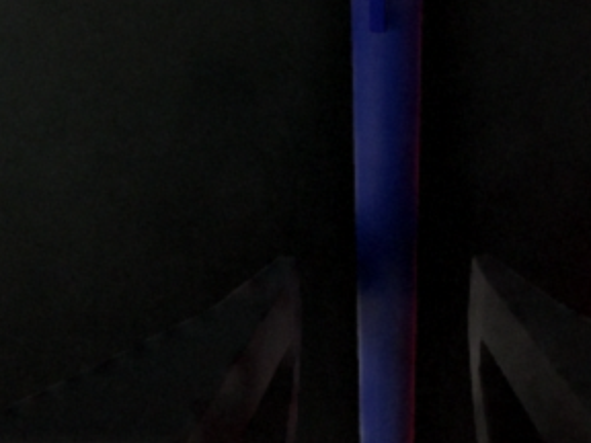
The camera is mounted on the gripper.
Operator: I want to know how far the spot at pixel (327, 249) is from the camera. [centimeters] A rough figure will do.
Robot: 16 centimeters
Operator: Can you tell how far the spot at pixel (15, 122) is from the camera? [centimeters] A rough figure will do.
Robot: 15 centimeters
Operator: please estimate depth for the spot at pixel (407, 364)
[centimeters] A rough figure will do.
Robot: 16 centimeters
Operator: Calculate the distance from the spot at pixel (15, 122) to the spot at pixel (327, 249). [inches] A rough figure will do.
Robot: 2 inches
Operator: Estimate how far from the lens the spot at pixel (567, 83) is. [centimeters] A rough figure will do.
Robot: 14 centimeters
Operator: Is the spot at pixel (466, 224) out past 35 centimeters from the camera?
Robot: no
